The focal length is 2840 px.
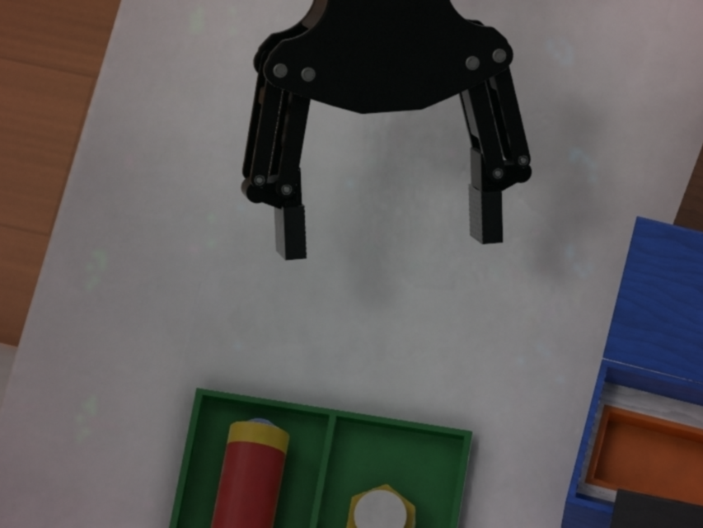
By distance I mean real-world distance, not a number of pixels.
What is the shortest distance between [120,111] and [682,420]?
27.6cm

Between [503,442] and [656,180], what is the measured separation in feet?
0.409

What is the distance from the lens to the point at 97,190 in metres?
1.135

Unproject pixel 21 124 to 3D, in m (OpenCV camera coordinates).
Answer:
(-0.228, -0.096, 1.958)

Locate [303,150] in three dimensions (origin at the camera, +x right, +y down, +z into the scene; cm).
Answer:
(-1.9, -4.5, 113.8)

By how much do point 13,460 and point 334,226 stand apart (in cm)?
15.6

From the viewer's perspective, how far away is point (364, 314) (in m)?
1.115

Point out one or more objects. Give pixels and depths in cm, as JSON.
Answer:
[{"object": "red cylinder", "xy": [258, 441], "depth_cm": 107.1}]

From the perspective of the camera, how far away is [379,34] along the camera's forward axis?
1.005m

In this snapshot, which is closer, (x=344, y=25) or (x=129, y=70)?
(x=344, y=25)

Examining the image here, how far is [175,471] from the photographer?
109.5cm

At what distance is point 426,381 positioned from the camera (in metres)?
1.105

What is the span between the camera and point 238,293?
3.671ft

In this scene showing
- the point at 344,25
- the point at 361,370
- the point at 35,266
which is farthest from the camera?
the point at 35,266

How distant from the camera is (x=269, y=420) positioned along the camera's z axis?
1098 millimetres

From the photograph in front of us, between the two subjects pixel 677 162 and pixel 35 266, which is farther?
pixel 35 266

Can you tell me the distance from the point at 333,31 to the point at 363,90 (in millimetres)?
24

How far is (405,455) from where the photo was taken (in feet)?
3.581
